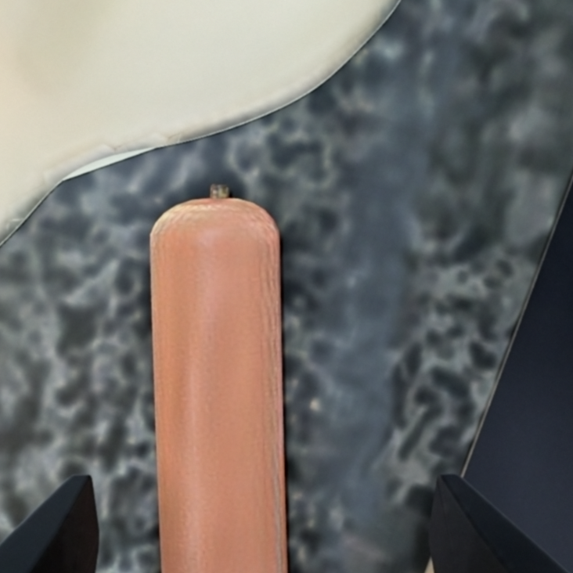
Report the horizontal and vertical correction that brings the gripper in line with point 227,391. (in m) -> left by 0.006m, up by 0.004m
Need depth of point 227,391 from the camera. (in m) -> 0.125m
